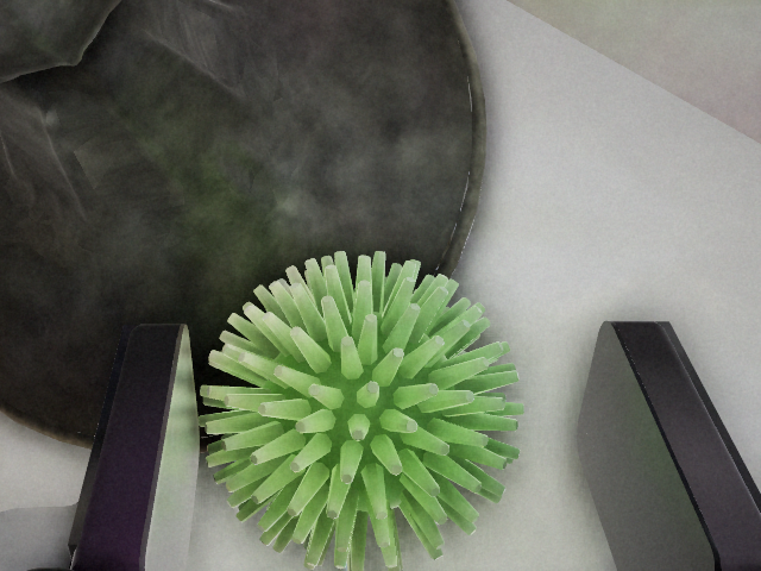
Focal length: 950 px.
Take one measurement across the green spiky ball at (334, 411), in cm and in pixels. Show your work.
Physical size ≈ 3.5 cm
Opposite edges: (232, 411), (524, 411)
Apparent size = 524 - 232 = 292 px
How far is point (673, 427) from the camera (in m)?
0.097
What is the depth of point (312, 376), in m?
0.108
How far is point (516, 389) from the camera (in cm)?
13.6
